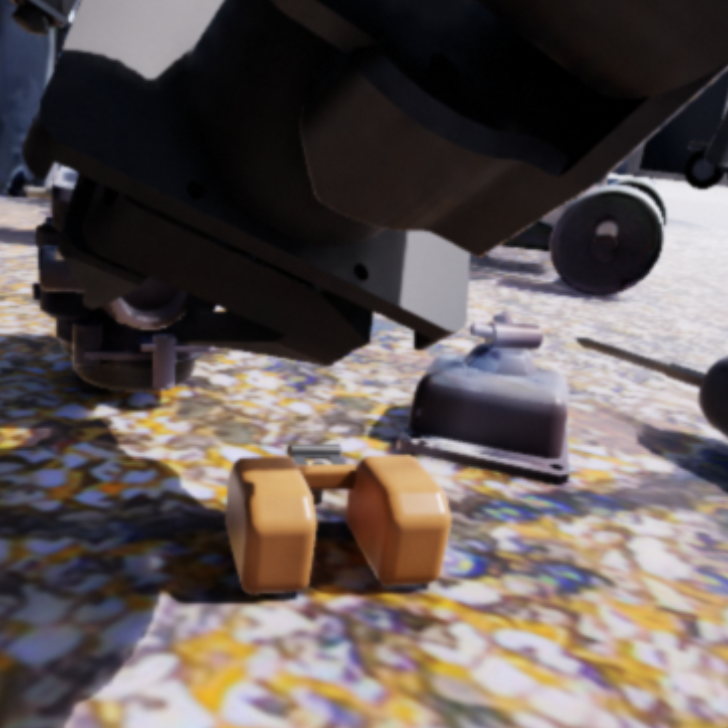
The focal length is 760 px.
Question: How far away does the grey float bowl cover at 465,421 sit from the point where this was shot? Answer in a sentence.
Answer: The grey float bowl cover at 465,421 has a depth from the camera of 10.6 inches.

Question: What depth would a depth sensor at the camera report for the orange float at 260,497? Answer in a sentence.
Answer: Looking through the camera, the orange float at 260,497 is about 6.6 inches away.

Question: The spot at 433,258 vs the spot at 529,220, which is nearer the lens? Answer in a sentence.
Answer: Checking the spot at 433,258 against the spot at 529,220, the one with less depth is the spot at 529,220.

